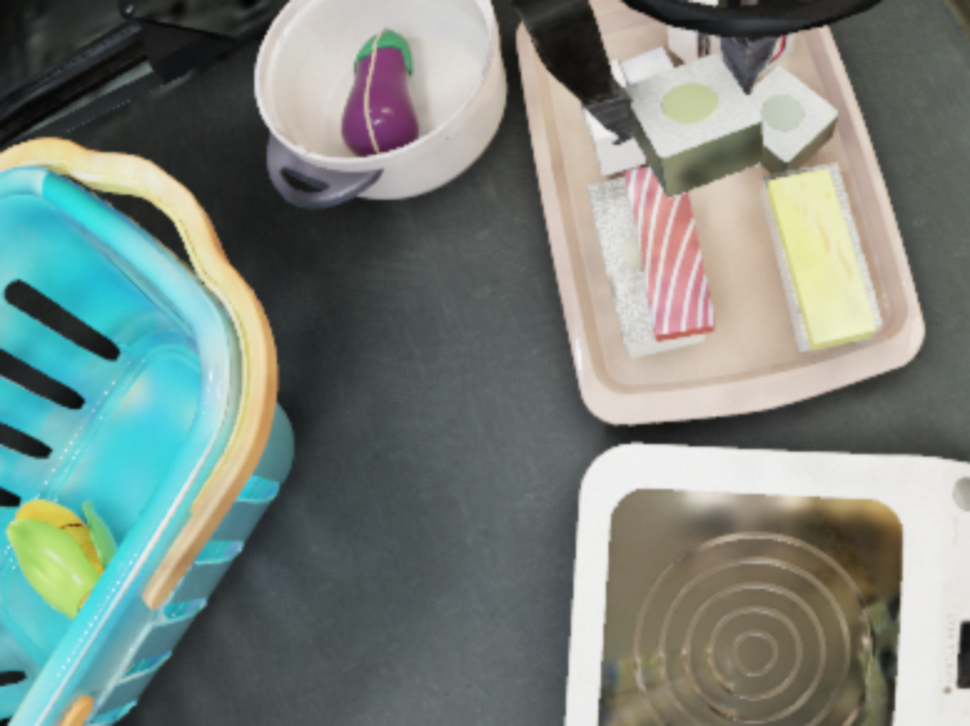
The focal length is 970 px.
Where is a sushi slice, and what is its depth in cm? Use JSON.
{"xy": [689, 135], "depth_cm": 30.9}
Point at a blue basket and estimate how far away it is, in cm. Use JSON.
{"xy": [203, 460], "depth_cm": 29.8}
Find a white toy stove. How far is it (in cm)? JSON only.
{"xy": [846, 702], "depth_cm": 33.6}
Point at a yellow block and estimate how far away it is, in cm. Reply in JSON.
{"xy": [824, 265], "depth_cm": 38.4}
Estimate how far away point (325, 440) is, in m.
0.433
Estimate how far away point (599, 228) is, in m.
0.416
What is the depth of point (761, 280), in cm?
42.1
